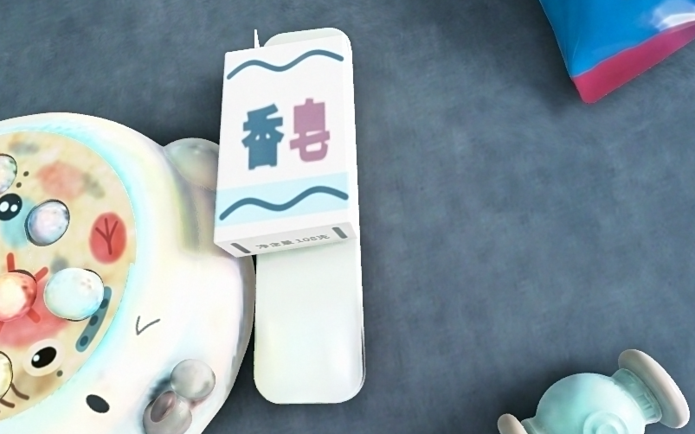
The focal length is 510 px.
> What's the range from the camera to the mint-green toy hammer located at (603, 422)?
203 mm
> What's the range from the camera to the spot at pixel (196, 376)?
232 mm
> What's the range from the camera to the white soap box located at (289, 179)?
227 mm
